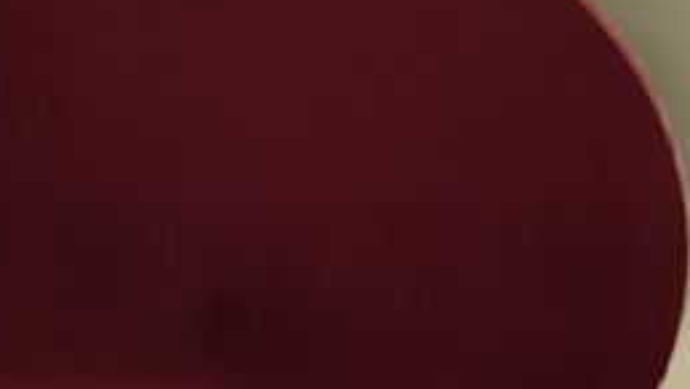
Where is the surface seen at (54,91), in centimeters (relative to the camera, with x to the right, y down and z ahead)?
(-2.6, -0.9, 8.8)

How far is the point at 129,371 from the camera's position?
0.102 m

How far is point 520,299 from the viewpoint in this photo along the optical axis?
0.102 meters

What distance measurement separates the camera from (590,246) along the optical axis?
10.0cm

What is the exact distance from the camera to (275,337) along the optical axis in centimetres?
10.2

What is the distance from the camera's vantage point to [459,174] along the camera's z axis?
0.095m

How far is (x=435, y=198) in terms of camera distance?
0.314 ft

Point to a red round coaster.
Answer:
(113, 219)

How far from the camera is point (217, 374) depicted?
0.103 meters

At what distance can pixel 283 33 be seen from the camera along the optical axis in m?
0.087

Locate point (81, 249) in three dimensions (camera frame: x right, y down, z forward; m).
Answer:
(-0.026, 0.005, 0.095)

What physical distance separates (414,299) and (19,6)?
0.047 m

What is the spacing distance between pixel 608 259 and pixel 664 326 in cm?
1.1

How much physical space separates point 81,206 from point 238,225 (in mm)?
15
